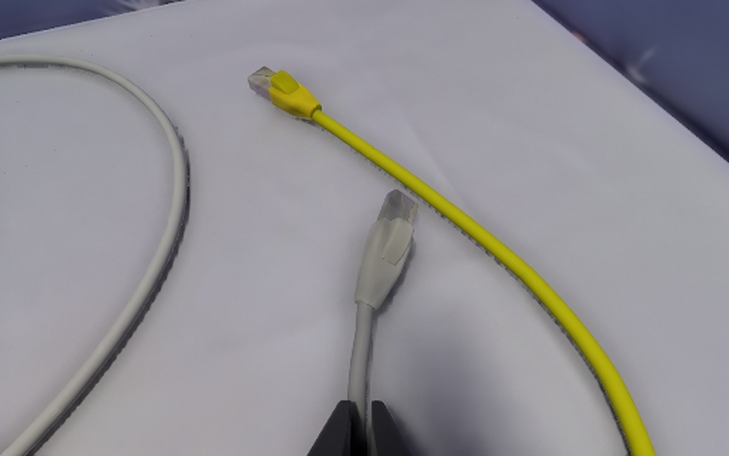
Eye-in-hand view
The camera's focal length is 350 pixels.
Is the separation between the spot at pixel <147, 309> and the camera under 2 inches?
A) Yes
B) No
B
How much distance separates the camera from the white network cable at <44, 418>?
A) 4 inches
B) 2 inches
A
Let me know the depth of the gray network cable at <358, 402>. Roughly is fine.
4 inches.
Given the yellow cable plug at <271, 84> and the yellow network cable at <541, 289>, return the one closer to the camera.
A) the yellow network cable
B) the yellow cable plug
A
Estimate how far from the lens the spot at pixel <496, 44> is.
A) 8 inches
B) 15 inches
A
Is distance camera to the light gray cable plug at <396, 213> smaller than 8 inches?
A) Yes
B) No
A
